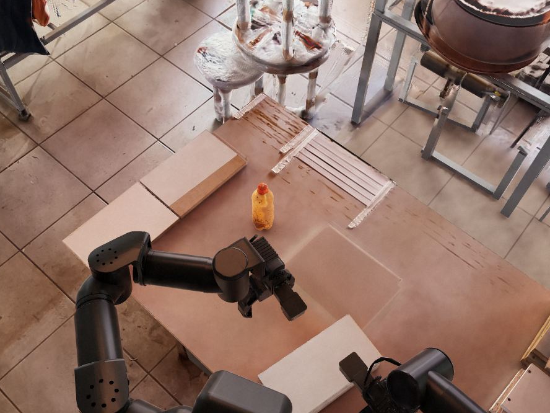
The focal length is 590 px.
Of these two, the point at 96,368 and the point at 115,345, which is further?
the point at 115,345

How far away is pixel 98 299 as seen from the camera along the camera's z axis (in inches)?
47.14

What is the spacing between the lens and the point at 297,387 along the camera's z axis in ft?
4.93

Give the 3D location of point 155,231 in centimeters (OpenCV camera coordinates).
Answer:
(-36.6, 7.7, 182.2)

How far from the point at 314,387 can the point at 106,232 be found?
785 mm

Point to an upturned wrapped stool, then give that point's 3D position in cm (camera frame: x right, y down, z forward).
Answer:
(269, 38), at (-2.7, -77.7, 271.8)

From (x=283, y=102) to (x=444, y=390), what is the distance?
6.748ft

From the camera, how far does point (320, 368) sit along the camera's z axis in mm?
1530

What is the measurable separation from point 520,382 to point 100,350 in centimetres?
106.8

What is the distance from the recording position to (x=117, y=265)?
3.981 ft

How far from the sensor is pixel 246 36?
107.14 inches

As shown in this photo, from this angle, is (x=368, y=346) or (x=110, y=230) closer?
(x=368, y=346)

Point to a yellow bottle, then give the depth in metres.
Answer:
(266,207), 1.726 metres

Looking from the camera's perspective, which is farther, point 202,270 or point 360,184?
point 360,184

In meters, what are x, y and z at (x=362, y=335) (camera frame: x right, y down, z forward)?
(0.232, 0.344, 1.578)

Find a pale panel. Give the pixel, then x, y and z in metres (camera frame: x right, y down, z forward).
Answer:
(193, 163), at (-0.270, -0.143, 1.960)

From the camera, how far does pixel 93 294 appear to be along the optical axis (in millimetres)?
1202

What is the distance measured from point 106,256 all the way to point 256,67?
1.68 m

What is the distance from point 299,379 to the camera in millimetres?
1514

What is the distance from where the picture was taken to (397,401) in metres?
1.09
